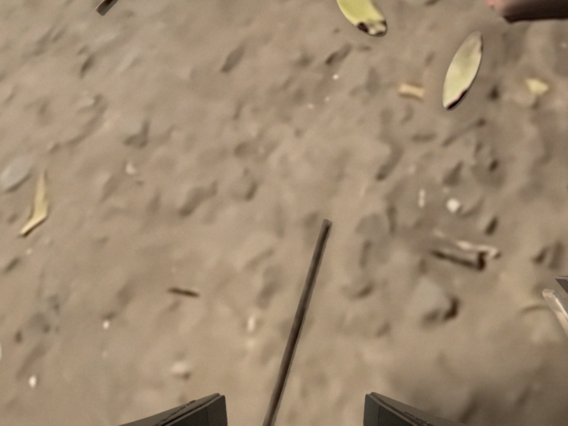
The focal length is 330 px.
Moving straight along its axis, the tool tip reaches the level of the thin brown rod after 3.5 inches.
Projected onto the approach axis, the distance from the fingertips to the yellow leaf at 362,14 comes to 7.7 inches.
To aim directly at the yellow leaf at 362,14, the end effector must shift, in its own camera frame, up.
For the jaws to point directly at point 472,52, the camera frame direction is up.
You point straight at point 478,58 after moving 4.7 inches to the right and 3.9 inches up.
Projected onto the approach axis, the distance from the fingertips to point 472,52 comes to 6.6 inches.
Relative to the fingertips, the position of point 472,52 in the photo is higher.
